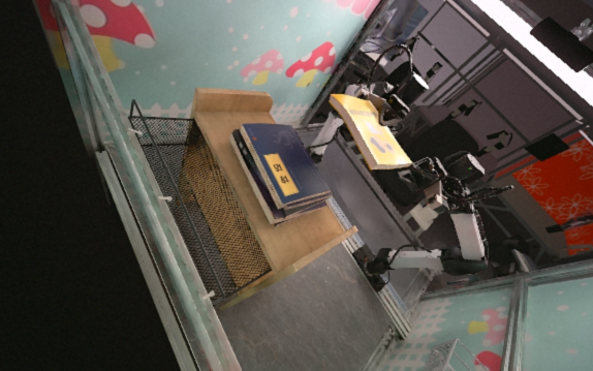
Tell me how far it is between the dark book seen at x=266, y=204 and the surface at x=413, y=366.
Around 86.2 cm.
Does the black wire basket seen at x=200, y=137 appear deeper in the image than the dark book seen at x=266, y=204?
Yep.
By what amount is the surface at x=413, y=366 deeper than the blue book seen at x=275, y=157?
Around 34.4 cm.
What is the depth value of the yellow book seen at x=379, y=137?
Around 51.9 cm.
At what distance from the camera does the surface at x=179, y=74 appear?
Around 74.6 cm.
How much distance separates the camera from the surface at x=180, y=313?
Around 62.6 cm.
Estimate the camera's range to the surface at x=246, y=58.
Around 82.7 cm.
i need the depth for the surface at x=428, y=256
Around 82.1 cm.
